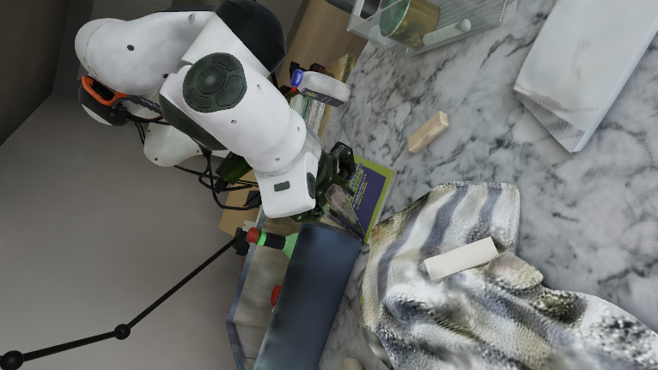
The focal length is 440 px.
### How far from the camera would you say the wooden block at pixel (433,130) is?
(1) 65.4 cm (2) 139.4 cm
1

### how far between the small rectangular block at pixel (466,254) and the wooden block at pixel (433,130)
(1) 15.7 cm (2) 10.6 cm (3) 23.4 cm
3

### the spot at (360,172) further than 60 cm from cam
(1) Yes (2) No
1

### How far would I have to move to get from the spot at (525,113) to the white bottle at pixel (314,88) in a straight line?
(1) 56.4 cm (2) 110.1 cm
1

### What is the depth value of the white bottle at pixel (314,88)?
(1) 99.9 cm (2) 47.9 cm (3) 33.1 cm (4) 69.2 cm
1

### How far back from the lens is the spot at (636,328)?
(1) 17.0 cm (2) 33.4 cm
2

